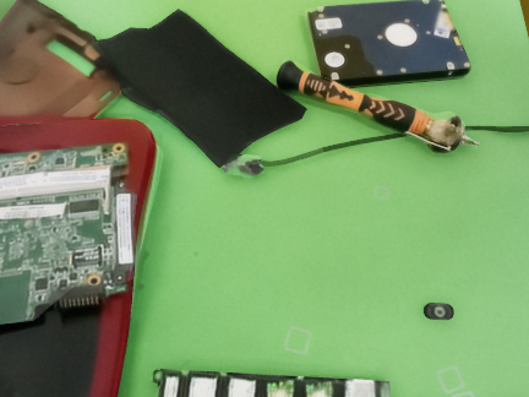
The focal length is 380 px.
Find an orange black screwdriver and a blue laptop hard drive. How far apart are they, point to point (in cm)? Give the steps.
Orange black screwdriver: pixel (387, 112), depth ~ 23.4 cm
Blue laptop hard drive: pixel (426, 33), depth ~ 27.2 cm
Gap across the image ~ 7.5 cm
Depth gap = 27.2 - 23.4 = 3.8 cm
Total distance = sqrt(gap across the image**2 + depth gap**2) = sqrt(7.5**2 + 3.8**2) = 8.4 cm
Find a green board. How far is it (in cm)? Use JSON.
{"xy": [50, 204], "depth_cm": 20.0}
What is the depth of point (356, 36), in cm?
27.1
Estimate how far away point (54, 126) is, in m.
0.225
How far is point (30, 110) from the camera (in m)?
0.232
